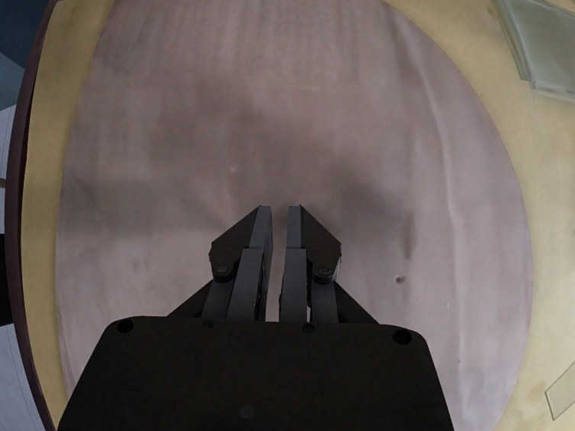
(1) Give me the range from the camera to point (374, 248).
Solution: 188 millimeters.
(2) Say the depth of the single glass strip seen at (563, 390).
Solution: 129 millimeters.
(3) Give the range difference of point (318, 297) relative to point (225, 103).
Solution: -94 millimeters.
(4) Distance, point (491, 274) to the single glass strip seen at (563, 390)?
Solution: 116 millimeters.
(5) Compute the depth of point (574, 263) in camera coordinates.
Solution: 185 millimeters.
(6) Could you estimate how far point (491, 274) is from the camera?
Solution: 184 millimeters.
